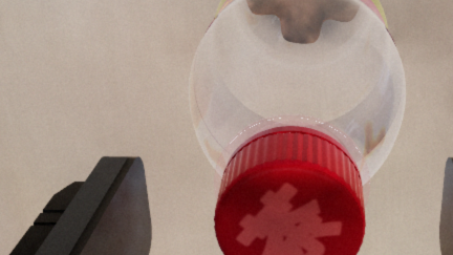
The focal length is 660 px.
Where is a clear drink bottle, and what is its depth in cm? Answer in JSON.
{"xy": [283, 16], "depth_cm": 16.2}
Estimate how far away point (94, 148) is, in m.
0.378
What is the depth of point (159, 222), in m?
0.400
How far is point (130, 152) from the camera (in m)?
0.379
